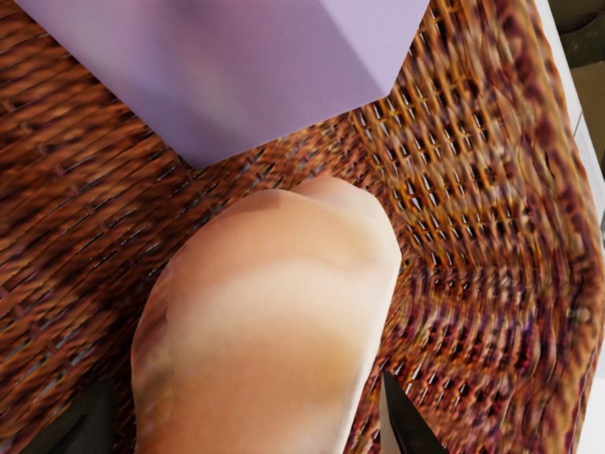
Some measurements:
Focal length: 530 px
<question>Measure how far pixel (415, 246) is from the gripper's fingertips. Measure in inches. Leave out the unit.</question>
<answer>4.7</answer>
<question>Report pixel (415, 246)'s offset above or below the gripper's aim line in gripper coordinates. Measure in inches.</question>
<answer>1.1 down</answer>
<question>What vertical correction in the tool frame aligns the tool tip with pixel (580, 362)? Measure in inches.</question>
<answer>1.6 down</answer>
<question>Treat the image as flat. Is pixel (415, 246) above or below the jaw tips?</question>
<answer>above</answer>
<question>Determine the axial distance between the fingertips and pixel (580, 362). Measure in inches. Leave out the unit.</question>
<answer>1.9</answer>
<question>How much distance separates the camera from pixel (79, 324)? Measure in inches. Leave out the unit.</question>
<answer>4.6</answer>
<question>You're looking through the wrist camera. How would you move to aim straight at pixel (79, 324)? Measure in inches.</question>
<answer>1.5 to the left and 0.3 up</answer>
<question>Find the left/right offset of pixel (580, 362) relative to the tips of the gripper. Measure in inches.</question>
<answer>4.0 to the right</answer>
